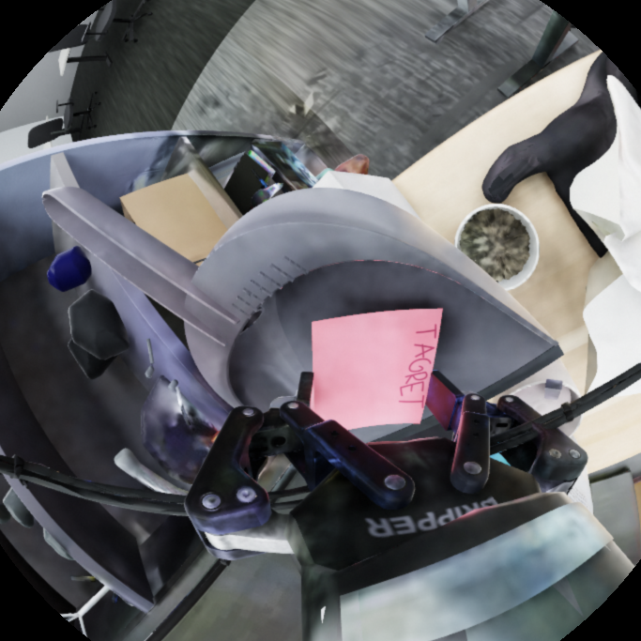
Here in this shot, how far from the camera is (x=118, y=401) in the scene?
638 mm

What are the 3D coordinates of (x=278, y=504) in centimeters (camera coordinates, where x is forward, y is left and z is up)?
(9.8, 1.9, -8.0)

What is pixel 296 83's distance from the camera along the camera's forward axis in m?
1.090

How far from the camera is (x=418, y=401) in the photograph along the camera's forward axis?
156 mm

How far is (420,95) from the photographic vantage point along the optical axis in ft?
2.851

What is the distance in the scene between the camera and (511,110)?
0.542 feet

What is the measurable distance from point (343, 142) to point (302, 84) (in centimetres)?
45.0

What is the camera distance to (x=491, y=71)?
64.4 centimetres

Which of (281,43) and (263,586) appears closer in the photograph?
(263,586)

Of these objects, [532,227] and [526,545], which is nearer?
[526,545]

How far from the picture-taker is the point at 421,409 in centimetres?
15.5

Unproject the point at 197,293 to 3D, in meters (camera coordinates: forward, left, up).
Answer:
(0.126, 0.062, 0.014)

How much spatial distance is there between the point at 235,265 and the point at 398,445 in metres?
0.098

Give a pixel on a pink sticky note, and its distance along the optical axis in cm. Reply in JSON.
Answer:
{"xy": [384, 373], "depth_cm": 15.7}

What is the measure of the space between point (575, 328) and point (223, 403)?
1.875 ft

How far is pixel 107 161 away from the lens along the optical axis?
0.518m

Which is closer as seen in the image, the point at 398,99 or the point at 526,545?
the point at 526,545

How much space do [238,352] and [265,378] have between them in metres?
0.035
